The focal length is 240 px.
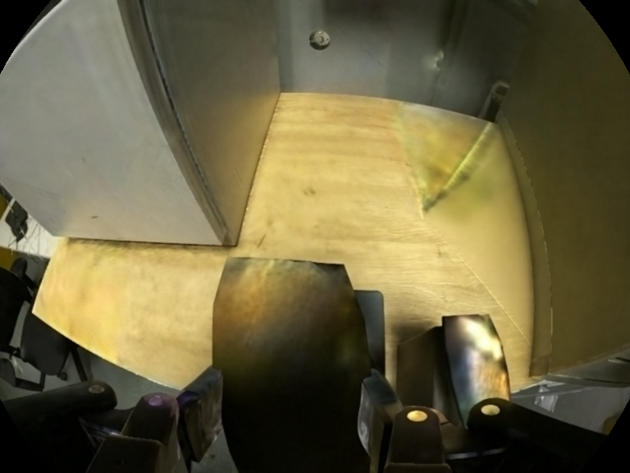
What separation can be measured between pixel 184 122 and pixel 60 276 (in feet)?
1.37

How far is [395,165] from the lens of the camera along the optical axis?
393mm

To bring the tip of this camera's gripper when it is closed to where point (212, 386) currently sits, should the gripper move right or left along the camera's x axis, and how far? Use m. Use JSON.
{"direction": "left", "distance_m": 0.025}

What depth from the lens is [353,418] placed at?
67 mm

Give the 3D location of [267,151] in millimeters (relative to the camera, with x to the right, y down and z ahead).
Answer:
(-84, -151, 412)

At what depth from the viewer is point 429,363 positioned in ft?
0.50

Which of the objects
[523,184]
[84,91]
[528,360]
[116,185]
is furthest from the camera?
[523,184]

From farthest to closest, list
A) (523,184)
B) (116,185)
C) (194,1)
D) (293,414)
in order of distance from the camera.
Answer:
(523,184) → (116,185) → (194,1) → (293,414)

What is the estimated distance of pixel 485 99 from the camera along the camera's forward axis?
76.8cm

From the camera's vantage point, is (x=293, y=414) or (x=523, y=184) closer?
(x=293, y=414)

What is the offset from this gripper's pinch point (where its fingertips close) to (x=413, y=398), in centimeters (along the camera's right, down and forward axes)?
(9.2, 7.3, 7.2)

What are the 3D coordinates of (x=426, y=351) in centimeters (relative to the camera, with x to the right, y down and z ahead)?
(8.7, 8.9, 16.1)

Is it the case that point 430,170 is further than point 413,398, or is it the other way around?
point 430,170

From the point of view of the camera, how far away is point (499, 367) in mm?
109

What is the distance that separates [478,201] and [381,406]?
41.2 cm

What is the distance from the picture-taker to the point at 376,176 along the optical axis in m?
0.38

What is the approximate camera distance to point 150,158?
0.15m

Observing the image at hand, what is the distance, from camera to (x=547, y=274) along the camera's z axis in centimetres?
23.6

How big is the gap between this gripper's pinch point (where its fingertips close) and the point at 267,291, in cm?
4.3

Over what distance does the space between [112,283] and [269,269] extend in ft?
1.09

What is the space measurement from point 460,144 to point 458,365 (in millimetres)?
488

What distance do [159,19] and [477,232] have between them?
1.442 feet

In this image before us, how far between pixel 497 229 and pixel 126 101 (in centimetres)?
47.7

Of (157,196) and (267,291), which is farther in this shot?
(157,196)

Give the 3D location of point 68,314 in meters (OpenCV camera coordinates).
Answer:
(-0.399, 0.126, 0.235)

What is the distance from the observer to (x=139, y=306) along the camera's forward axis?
256mm

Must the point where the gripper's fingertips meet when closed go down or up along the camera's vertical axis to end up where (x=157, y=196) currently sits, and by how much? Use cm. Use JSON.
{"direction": "up", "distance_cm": 9.9}
